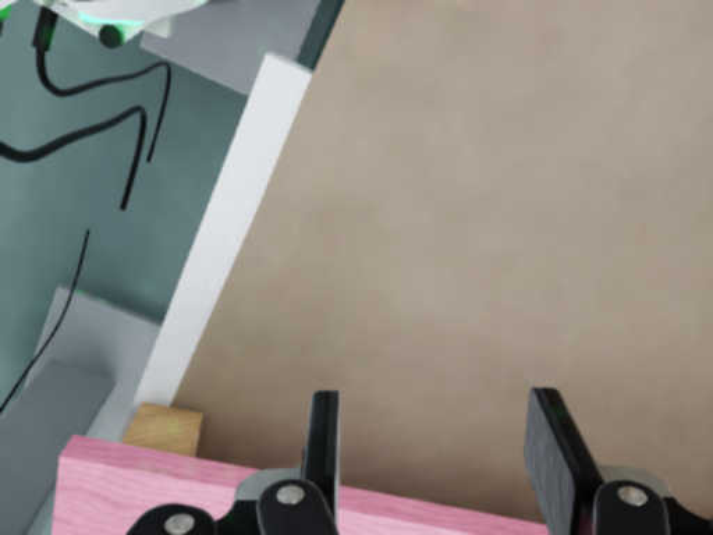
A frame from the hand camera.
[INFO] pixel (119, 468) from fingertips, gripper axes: left by 14 cm, then down by 14 cm, then forward by 16 cm
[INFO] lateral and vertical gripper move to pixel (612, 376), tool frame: right by 15 cm, then down by 14 cm
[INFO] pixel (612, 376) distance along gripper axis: 26 cm
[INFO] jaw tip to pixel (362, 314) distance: 28 cm
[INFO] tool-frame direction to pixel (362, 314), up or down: down
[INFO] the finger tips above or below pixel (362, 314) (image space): below
